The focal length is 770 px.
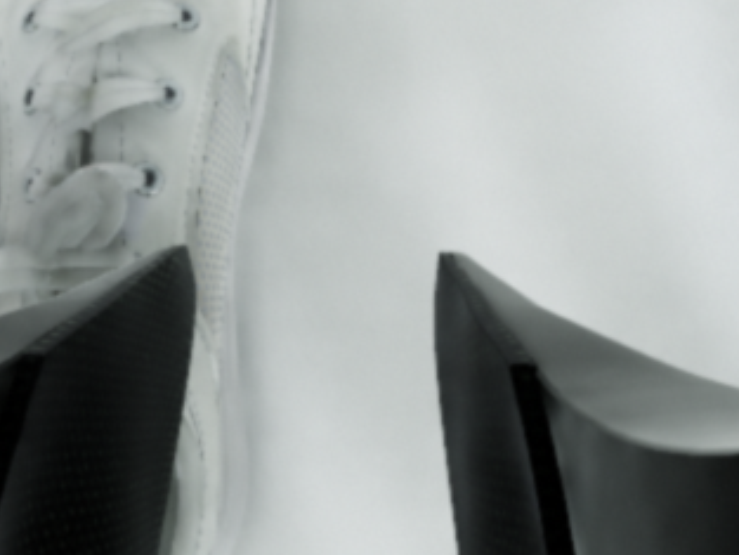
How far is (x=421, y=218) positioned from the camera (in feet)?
0.768

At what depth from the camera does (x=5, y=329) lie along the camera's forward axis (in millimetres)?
68

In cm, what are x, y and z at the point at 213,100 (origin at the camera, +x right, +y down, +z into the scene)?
(-3.5, -3.9, 16.6)

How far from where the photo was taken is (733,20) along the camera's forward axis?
243 millimetres

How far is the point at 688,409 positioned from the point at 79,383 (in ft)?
0.185

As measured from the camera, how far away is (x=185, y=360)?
117mm

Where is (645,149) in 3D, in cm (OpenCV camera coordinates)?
(9.2, -4.1, 24.2)

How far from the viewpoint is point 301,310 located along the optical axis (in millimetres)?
232

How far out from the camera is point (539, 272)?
24.1cm

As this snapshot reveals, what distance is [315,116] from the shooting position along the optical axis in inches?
8.93

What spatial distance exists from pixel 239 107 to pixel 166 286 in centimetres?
8.5

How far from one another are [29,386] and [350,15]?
0.189 m

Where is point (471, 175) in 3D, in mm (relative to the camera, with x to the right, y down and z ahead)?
(31, -31, 235)

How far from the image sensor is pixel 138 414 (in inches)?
3.66

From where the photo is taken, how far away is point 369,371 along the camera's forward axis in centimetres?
23.6
